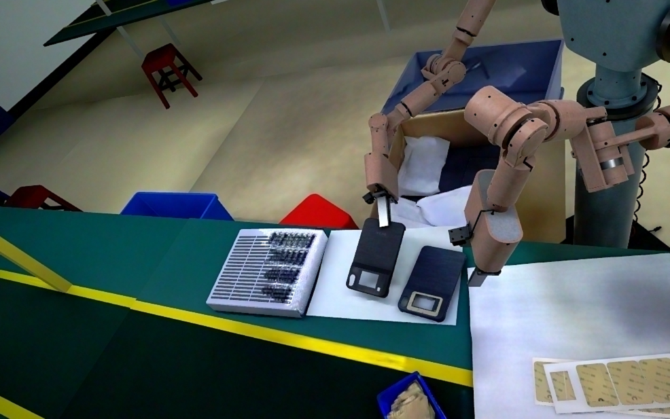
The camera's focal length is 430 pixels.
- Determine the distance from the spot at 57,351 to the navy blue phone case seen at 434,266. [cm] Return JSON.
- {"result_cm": 131.1}
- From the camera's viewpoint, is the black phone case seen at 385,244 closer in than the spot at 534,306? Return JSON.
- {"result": false}
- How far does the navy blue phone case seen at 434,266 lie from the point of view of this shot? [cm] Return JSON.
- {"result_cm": 113.1}
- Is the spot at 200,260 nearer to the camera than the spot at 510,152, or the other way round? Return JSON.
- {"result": "spot at 510,152"}
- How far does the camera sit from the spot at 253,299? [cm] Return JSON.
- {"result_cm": 124.1}
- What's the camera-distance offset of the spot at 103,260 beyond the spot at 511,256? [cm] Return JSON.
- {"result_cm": 63.6}
